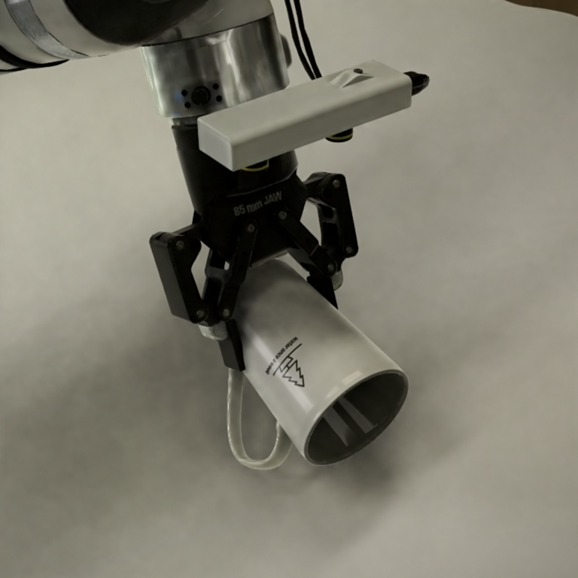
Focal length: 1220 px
- Could you figure out which of the spot at <435, 66> and the spot at <576, 443> is farther away? Return JSON.
- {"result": "spot at <435, 66>"}
- Depth reading at the white cup at <305, 387> in centimeters? Return JSON.
- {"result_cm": 76.6}
- What is the distance between the camera and the spot at <177, 216> in centimeters? Return JSON.
- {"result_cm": 98.6}
- Check whether the distance from the camera to the spot at <177, 529> is below 100 cm. Return JSON.
- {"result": true}
- Give me the direct distance from the white cup at <305, 387> to the spot at <420, 101>. Use centimeters. Return JSON.
- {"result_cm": 36.4}
